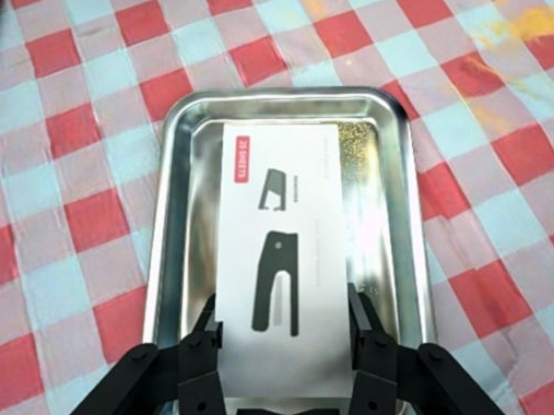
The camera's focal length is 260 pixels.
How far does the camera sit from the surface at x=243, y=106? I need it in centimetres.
About 20.4cm.
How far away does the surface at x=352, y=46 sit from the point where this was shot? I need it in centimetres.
About 22.3cm.
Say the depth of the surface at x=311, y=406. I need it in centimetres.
About 16.8cm.
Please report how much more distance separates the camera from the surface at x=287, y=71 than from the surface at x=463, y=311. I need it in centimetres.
About 4.0cm.
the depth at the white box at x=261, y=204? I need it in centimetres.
About 12.6cm.
